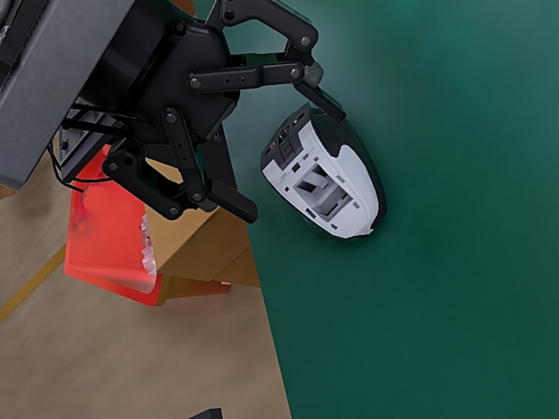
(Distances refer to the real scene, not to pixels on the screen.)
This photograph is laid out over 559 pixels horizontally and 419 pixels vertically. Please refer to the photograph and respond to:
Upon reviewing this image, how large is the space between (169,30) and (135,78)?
3.6 cm

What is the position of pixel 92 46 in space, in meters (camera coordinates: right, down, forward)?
(-0.073, -0.064, 0.190)

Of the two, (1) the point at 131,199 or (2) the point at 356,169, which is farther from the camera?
(1) the point at 131,199

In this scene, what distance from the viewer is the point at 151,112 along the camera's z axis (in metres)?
0.288

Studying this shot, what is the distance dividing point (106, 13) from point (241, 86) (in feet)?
0.340

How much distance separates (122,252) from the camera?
1.852 meters

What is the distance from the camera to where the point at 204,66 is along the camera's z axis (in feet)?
0.908

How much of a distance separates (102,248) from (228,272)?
826 millimetres

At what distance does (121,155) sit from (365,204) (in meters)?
0.154

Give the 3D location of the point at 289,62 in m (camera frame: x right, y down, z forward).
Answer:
(0.006, -0.084, 0.279)

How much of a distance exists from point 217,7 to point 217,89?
4.4 centimetres

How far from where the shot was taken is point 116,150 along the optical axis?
0.306 metres

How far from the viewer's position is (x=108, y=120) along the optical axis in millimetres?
634

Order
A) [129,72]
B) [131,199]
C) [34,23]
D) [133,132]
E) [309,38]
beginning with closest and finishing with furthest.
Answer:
1. [34,23]
2. [129,72]
3. [309,38]
4. [133,132]
5. [131,199]

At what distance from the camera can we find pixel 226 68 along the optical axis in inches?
10.90

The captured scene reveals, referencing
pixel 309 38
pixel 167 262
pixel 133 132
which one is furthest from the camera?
pixel 167 262

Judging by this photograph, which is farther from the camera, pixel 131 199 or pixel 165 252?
pixel 131 199

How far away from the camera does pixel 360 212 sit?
308 mm

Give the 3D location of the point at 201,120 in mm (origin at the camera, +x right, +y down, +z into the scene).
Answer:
(-47, -54, 294)

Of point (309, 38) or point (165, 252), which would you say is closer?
point (309, 38)

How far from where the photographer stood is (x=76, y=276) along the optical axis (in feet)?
5.374

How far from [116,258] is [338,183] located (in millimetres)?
1666

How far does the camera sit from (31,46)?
0.612ft
